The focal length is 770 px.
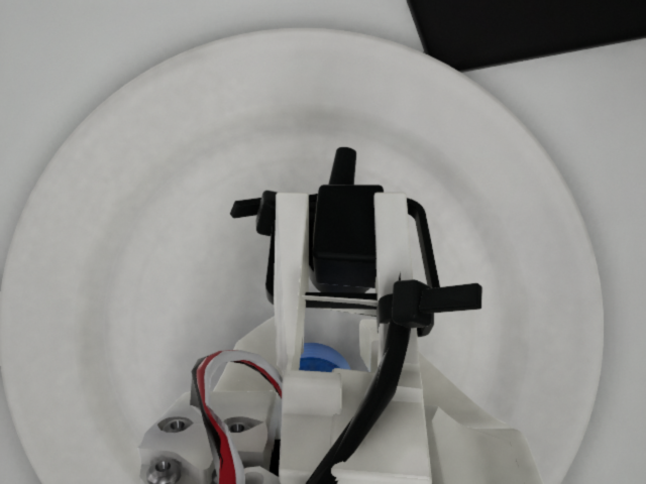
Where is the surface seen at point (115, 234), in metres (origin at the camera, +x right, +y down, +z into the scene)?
(-0.061, -0.002, 0.227)

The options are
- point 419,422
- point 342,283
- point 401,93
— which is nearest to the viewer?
point 419,422

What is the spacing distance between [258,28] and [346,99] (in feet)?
0.114

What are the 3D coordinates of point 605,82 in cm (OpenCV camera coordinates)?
(8.3, -4.7, 22.7)

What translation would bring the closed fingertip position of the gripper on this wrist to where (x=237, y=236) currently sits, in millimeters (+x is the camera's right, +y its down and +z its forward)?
(-21, -23, 24)

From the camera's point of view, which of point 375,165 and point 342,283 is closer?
point 342,283

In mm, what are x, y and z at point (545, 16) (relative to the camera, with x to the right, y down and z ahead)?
(63, -64, 218)

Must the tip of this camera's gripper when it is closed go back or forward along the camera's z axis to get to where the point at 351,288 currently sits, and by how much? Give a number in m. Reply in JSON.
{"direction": "back", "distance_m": 0.059}

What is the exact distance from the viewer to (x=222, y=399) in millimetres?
135

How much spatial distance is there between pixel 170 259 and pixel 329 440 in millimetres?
129

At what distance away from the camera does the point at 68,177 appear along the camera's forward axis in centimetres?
21.5

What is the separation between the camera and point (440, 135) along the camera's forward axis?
0.219 metres

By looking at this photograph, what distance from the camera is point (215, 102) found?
217 millimetres

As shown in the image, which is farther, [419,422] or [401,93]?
[401,93]

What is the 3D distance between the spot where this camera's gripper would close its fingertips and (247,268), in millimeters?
33

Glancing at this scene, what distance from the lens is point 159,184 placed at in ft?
0.745

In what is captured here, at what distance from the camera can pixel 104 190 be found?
0.219 metres

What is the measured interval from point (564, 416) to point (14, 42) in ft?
0.635

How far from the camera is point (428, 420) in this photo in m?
0.125

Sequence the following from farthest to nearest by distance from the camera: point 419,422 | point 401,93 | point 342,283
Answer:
1. point 401,93
2. point 342,283
3. point 419,422

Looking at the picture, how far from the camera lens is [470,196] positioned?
0.225 meters

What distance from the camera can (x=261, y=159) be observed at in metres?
0.227

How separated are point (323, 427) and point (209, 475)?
0.062 ft

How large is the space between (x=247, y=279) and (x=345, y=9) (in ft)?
0.278

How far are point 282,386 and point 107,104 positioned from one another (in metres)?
0.126

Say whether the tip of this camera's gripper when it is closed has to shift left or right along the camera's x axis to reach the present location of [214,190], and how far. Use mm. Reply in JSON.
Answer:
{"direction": "left", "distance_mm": 28}

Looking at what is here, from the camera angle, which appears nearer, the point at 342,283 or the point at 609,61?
the point at 342,283
